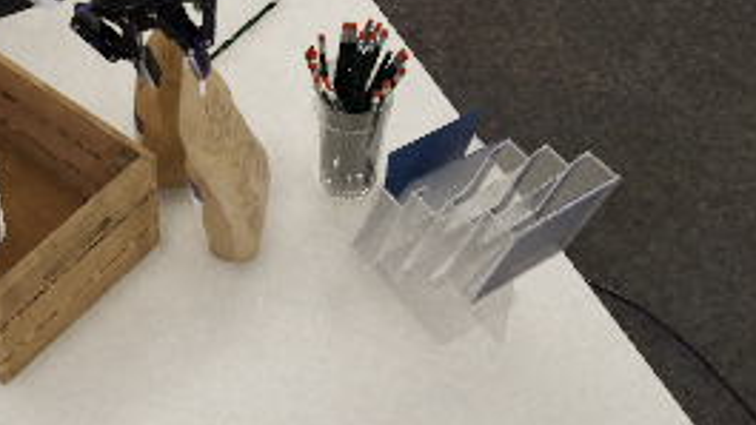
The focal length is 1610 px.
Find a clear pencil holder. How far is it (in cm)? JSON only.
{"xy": [349, 169], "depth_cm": 157.7}
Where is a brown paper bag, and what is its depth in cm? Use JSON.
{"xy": [209, 135], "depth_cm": 149.4}
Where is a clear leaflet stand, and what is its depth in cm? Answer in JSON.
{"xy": [455, 280], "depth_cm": 141.2}
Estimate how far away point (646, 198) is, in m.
2.54
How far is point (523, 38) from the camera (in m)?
2.75
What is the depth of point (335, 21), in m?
1.78
